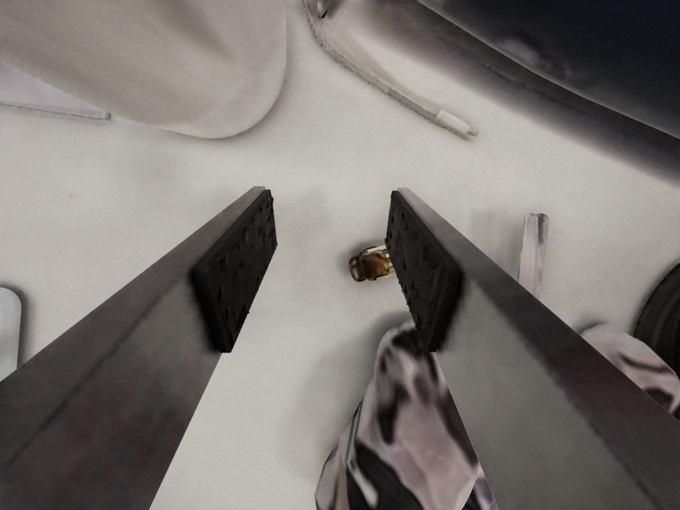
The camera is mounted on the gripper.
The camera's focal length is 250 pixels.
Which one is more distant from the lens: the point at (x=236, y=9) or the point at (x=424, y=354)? point at (x=424, y=354)
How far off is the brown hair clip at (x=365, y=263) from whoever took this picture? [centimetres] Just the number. 13.5
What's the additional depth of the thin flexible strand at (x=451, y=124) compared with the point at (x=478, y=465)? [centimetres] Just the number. 4.1
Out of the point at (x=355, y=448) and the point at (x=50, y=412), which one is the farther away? point at (x=355, y=448)
